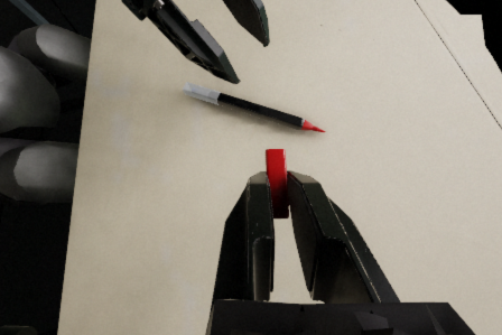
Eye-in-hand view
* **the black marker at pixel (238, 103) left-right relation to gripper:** Left.
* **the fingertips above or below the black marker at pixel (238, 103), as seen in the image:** Below.
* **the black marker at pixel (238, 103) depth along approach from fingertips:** 0.10 meters.
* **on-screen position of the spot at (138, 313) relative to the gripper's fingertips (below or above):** Below.
